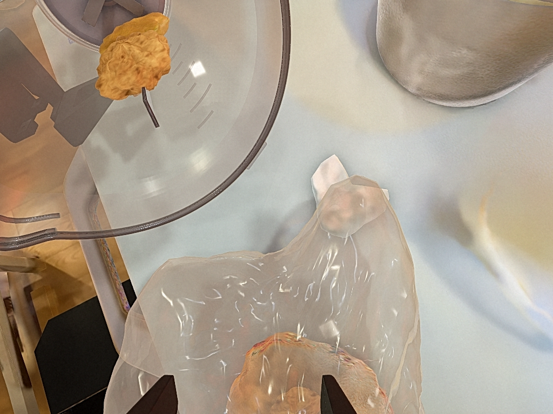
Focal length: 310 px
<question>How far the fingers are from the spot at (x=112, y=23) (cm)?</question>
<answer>~25.7 cm</answer>
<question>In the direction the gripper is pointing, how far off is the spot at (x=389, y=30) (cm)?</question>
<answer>~22.9 cm</answer>
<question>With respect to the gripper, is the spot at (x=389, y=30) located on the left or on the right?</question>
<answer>right</answer>
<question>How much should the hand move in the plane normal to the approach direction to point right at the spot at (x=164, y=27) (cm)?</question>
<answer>6.9 cm to the left / 12.4 cm up</answer>
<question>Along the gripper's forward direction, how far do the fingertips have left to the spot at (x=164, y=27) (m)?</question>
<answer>~0.179 m</answer>
